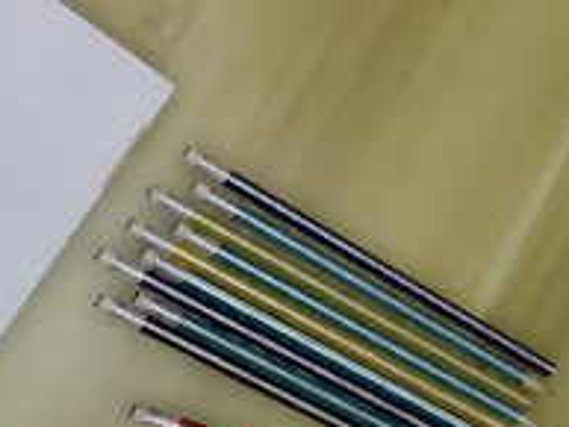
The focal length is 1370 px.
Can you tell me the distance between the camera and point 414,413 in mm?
579

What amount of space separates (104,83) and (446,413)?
199mm

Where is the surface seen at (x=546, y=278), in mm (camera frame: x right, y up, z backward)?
(116, -29, -602)

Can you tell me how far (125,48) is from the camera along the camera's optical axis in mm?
545

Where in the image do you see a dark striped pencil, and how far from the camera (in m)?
[402,413], 0.575 m

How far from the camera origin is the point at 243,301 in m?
0.555

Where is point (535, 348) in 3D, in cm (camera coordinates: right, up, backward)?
(11.1, -6.0, -60.1)

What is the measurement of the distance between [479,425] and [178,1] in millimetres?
221

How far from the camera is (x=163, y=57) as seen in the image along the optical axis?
21.62 inches

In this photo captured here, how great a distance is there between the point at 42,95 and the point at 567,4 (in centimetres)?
23.5

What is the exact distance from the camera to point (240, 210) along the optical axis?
0.553 metres

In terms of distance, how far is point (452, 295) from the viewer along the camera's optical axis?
1.932ft

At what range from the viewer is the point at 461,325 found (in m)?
0.586

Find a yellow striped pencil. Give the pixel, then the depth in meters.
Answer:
(169, 198), 0.544 meters

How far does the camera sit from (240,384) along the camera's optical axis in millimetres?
562
